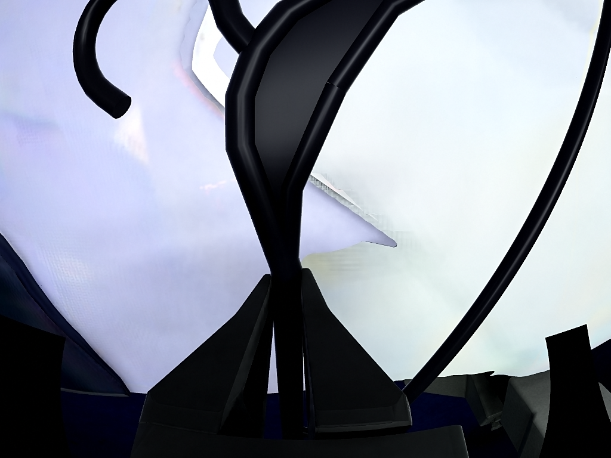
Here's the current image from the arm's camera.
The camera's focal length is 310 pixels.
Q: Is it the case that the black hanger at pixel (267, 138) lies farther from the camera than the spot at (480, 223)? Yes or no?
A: No.
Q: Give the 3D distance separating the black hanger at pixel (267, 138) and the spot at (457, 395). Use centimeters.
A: Approx. 113 centimeters.
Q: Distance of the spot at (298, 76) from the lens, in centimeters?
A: Approx. 10 centimeters.
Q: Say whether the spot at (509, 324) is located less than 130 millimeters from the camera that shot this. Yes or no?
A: No.
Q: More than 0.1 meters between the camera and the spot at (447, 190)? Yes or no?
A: Yes.
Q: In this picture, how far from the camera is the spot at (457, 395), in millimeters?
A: Approx. 877 millimeters.
